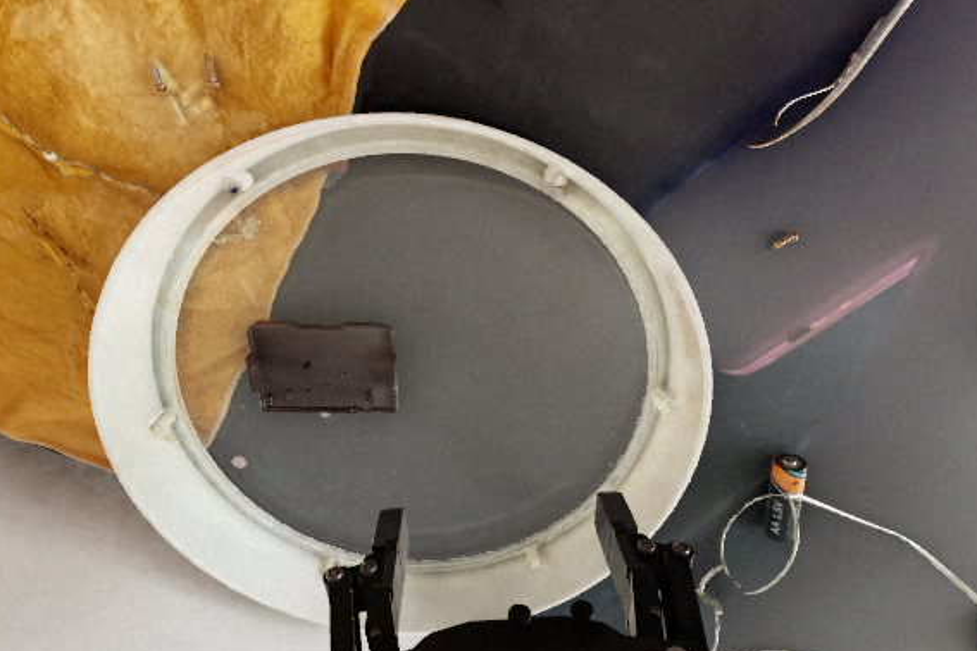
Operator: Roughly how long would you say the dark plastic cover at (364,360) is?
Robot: Approx. 5.6 cm.
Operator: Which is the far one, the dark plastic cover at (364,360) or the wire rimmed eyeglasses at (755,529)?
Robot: The wire rimmed eyeglasses.
